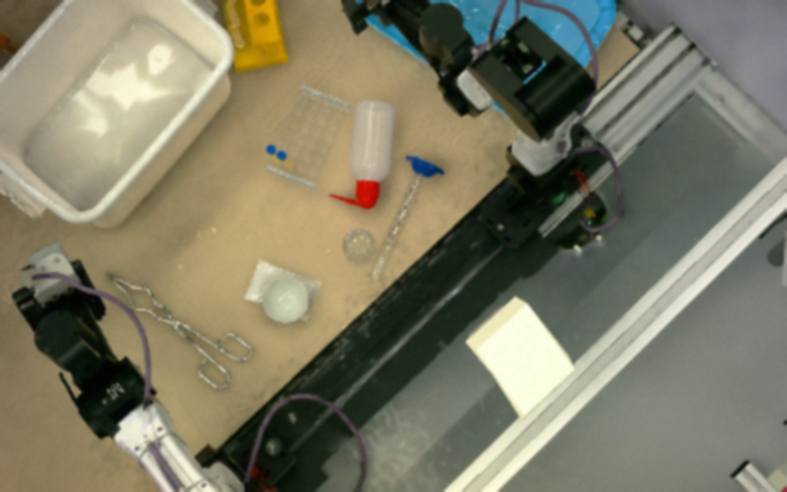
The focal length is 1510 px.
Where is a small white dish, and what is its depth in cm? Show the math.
Location: (278, 306)
Edges: (261, 299), (308, 299)
Size in the image = 308 − 261 = 47 px
True size ≈ 6.6 cm
Distance from the camera = focal length × true size ÷ size in the image = 1510 × 6.6 ÷ 47 = 212.0 cm
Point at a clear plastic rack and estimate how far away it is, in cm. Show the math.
Location: (308, 140)
Edges: (289, 181), (326, 93)
Size in the image = √((326 − 289)² + (181 − 93)²) = 95 px
True size ≈ 13.5 cm
Distance from the camera = focal length × true size ÷ size in the image = 1510 × 13.5 ÷ 95 = 214.6 cm
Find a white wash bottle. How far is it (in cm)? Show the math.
Location: (375, 137)
Edges: (368, 179), (376, 100)
Size in the image = √((376 − 368)² + (179 − 100)²) = 79 px
True size ≈ 11.2 cm
Distance from the camera = focal length × true size ÷ size in the image = 1510 × 11.2 ÷ 79 = 214.1 cm
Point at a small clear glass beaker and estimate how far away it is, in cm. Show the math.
Location: (365, 249)
Edges: (343, 248), (376, 248)
Size in the image = 376 − 343 = 33 px
True size ≈ 4.6 cm
Distance from the camera = focal length × true size ÷ size in the image = 1510 × 4.6 ÷ 33 = 210.5 cm
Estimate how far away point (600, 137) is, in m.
2.149
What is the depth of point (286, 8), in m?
2.195
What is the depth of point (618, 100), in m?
2.149
